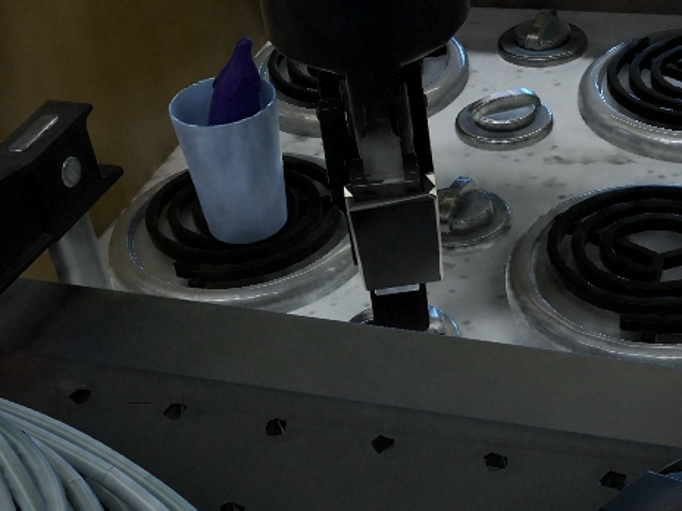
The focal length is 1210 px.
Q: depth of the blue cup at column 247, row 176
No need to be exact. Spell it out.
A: Twenty-one inches.
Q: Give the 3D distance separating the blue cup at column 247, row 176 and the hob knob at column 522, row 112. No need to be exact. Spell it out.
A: Seven inches.
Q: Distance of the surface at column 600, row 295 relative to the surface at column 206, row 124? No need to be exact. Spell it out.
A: Eight inches.
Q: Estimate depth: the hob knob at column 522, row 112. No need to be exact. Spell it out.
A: Twenty-five inches.
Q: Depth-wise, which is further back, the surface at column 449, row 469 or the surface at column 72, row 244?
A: The surface at column 72, row 244.
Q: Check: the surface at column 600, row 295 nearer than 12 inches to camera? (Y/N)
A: N.
